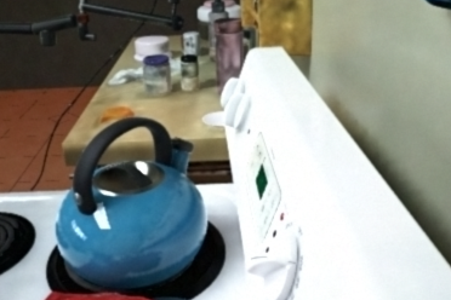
Q1. Set the gripper width for the blue kettle at 102,244: how wide is it?
A1. around 18.4 cm

Q2. how far is the blue kettle at 102,244 from the stove knob at 274,276 in real life
A2. around 28.3 cm

Q3. Identify the one closer to the camera: the kettle lid at 135,177 or the stove knob at 274,276.
A3. the stove knob

Q4. Please tell me the depth of the blue kettle at 102,244 as seen from the camera.
A4. around 57.8 cm

